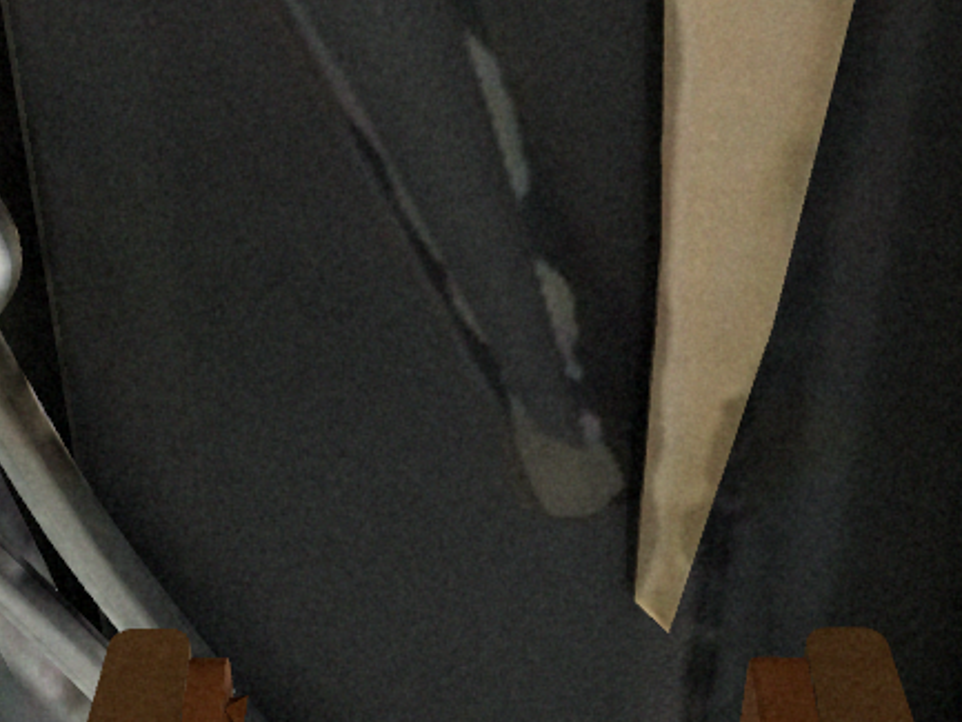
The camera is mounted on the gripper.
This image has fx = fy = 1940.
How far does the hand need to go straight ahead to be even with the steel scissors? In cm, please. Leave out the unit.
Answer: 4.7
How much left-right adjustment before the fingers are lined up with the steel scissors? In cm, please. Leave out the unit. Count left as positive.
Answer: +3.6
